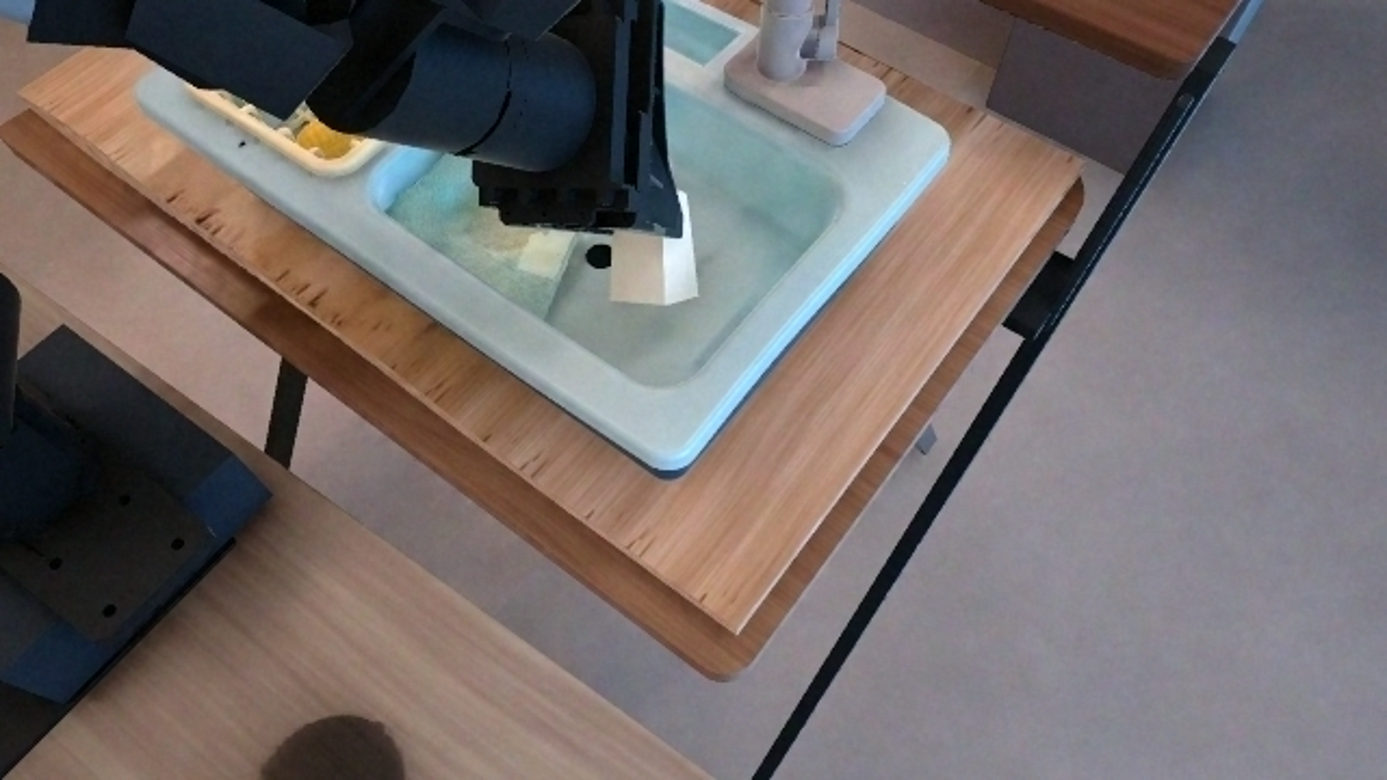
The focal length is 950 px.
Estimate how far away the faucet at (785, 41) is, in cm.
51.8
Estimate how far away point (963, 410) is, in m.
1.335
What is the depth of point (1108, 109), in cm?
148.2
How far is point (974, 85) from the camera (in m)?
1.656
